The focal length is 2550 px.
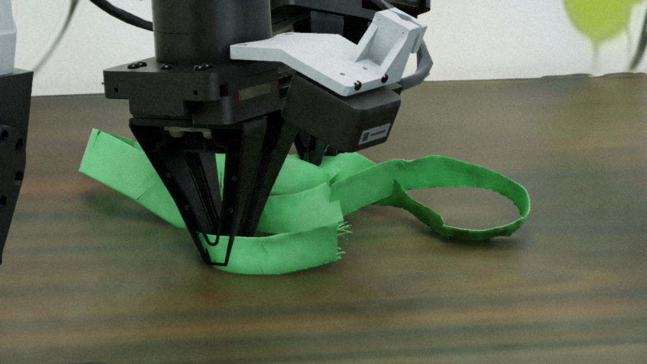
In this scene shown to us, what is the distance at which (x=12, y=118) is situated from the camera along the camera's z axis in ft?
3.349

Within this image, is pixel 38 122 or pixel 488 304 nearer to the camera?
pixel 488 304

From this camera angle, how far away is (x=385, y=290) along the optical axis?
48.45 inches

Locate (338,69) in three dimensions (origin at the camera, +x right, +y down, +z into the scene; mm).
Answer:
(7, -52, 1179)

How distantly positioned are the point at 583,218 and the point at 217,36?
0.820 feet

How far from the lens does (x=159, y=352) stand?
114.3cm

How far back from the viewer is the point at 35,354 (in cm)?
113.4

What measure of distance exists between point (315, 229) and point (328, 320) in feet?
0.210

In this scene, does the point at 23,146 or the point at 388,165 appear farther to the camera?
the point at 388,165

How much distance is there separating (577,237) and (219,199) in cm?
19.2

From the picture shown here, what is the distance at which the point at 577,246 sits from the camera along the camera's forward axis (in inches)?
51.34

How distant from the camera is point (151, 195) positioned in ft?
4.271

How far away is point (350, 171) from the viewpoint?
1.339 meters

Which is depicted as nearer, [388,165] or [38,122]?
[388,165]

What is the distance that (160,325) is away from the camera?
117.3 cm

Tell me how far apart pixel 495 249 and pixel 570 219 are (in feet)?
0.218

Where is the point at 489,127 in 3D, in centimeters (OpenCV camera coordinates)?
(9.7, -3.1, 148.3)

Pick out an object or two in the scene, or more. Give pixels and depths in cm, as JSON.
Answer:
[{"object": "green ribbon", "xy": [301, 222], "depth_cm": 129.9}]
